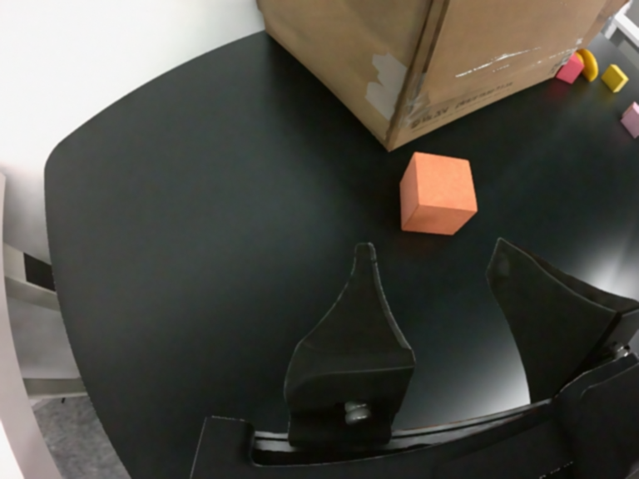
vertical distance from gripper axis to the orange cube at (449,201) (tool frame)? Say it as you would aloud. up by one centimetre
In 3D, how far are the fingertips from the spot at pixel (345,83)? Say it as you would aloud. fourteen centimetres
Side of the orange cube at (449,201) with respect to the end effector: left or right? right
